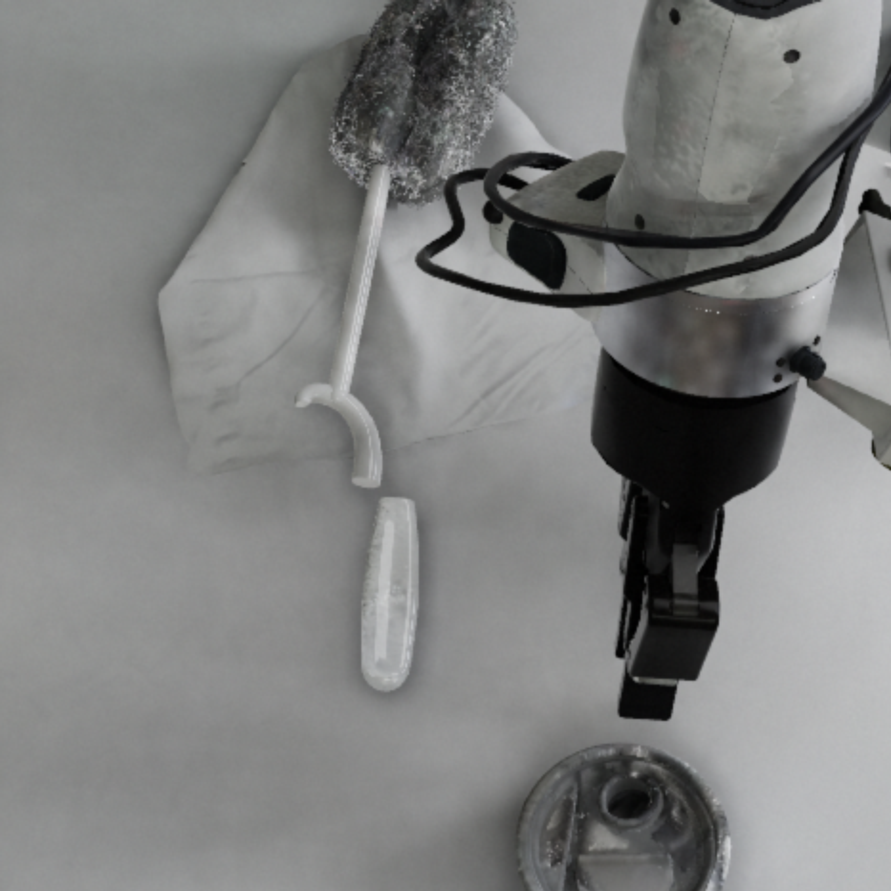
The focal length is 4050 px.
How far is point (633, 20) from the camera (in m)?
1.848
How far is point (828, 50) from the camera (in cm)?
139.3
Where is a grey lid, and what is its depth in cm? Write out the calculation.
Location: (630, 800)
Edges: (516, 829), (728, 829)
Size in the image = 728 - 516 = 212 px
Real size ~ 8.5 cm
Depth = focal length * real size / size in the image = 4050 * 8.5 / 212 = 162.4 cm
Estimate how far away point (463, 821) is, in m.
1.648
